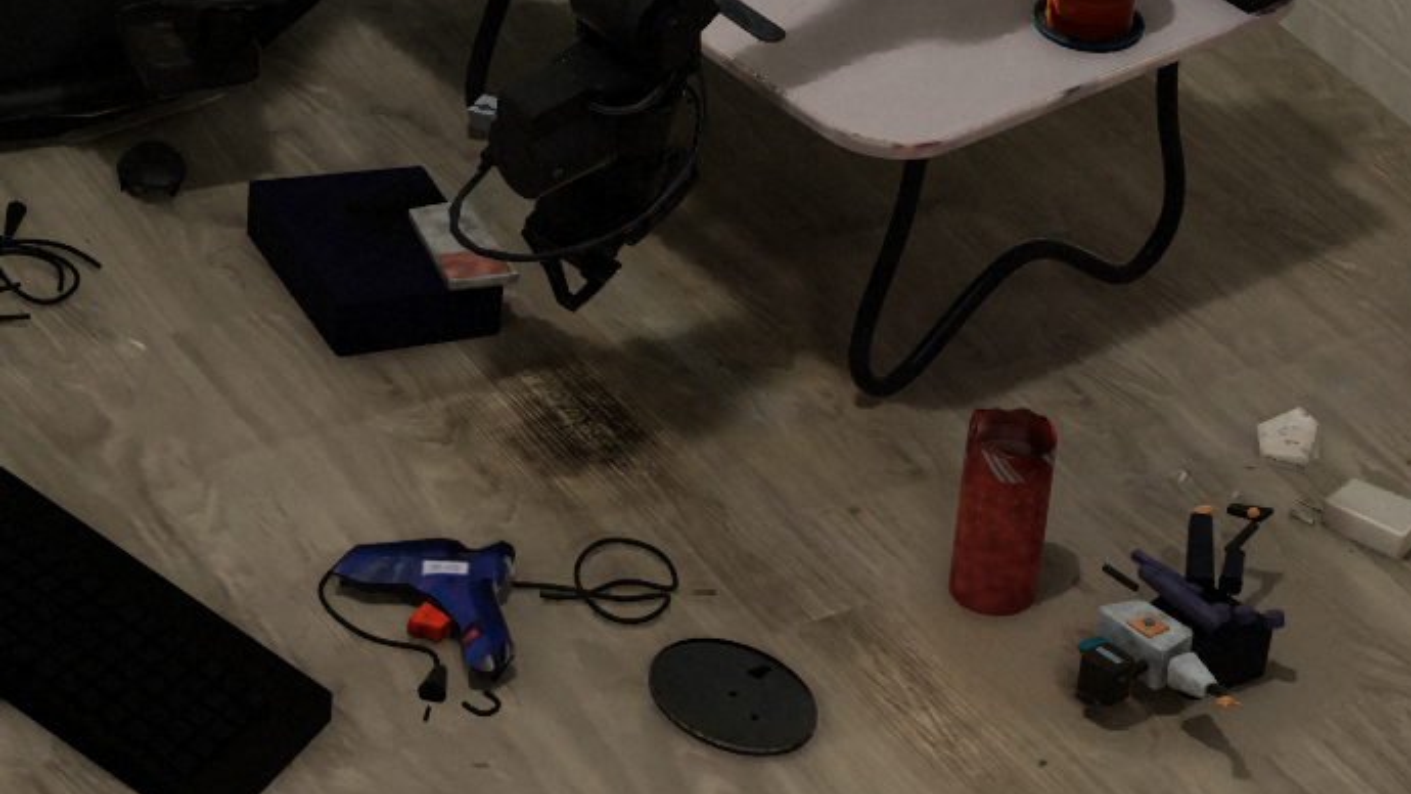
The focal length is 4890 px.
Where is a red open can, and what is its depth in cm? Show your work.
Pixel: (1027, 457)
Endpoints: (989, 615), (1015, 409)
Size in the image = sqrt((1015 - 989)^2 + (615 - 409)^2) = 208 px
Physical size ≈ 13.7 cm
Depth = focal length * physical size / size in the image = 4890 * 13.7 / 208 = 322.1 cm
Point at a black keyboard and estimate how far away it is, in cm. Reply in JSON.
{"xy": [80, 635], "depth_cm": 305.4}
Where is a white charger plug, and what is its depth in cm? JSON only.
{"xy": [1354, 512], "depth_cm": 330.8}
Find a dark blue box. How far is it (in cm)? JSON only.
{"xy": [326, 228], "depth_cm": 343.1}
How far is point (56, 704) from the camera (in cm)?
300.5
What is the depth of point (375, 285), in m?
3.38
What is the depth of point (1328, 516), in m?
3.32
